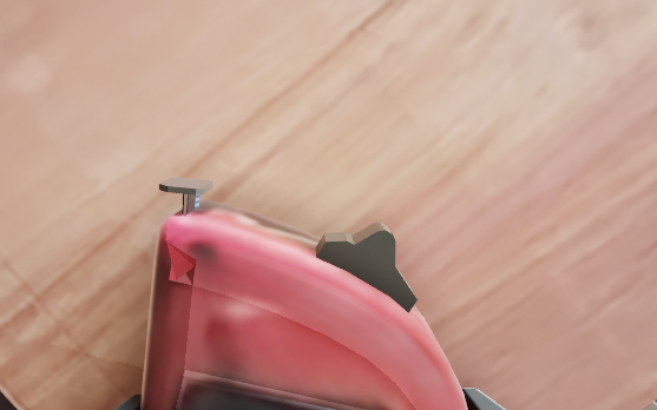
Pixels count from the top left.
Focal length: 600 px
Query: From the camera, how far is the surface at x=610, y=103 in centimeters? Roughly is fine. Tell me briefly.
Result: Its depth is about 13cm.
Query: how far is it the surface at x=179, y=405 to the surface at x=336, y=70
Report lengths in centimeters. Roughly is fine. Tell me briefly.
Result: approx 7cm
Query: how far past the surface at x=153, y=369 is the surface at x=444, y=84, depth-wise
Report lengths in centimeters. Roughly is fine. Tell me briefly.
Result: Estimated 3cm.
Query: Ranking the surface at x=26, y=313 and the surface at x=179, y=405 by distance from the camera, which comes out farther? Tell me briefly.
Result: The surface at x=26, y=313 is further away.
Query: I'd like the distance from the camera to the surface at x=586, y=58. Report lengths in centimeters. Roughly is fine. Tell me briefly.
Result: The depth is 13cm.
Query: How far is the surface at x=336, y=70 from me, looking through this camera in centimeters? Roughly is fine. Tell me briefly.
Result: Roughly 13cm from the viewpoint.
